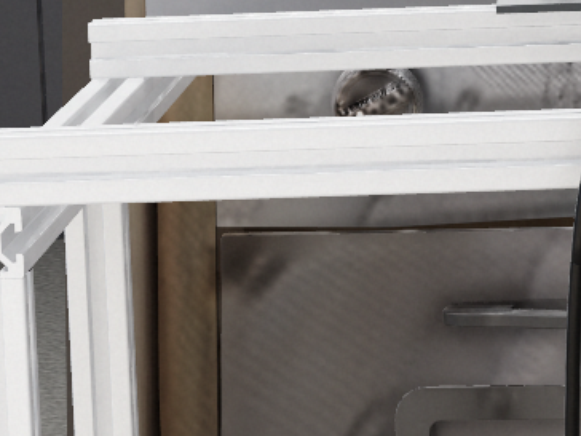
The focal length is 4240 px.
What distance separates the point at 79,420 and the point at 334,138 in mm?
295

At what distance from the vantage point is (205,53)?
152.1 centimetres

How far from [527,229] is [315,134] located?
65.7cm

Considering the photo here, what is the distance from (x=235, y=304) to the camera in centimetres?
184.5

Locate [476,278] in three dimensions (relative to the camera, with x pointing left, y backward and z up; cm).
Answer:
(-8.0, -182.6, -2.6)

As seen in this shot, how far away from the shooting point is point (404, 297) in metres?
1.833

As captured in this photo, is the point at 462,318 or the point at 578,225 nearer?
the point at 578,225

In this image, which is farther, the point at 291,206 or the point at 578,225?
the point at 291,206

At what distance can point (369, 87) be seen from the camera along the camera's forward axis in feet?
5.962

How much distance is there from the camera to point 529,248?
182.1 centimetres

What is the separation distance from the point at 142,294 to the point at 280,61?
1.102 ft

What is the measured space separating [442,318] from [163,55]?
33.4 centimetres

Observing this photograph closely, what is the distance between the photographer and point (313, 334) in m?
1.842

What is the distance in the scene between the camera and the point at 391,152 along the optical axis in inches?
46.38

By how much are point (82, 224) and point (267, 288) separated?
0.417 metres

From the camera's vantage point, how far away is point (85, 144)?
3.863ft

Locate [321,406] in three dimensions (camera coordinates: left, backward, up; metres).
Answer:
(-0.014, -1.845, -0.082)

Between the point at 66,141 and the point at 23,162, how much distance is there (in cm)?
1.6

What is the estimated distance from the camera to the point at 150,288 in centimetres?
186.5

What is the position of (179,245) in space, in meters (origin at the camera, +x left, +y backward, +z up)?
(0.048, -1.845, -0.012)
